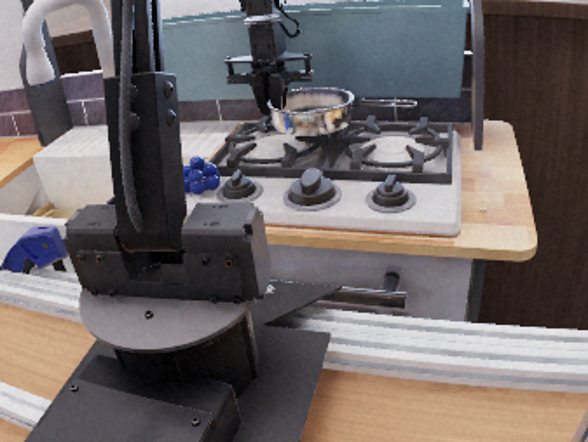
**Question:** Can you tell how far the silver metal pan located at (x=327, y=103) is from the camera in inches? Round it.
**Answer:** 24 inches

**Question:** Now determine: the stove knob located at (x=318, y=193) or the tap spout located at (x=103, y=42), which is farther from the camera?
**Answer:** the tap spout

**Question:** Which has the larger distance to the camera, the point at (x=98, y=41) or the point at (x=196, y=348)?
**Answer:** the point at (x=98, y=41)

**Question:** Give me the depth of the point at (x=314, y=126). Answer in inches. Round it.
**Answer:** 21 inches

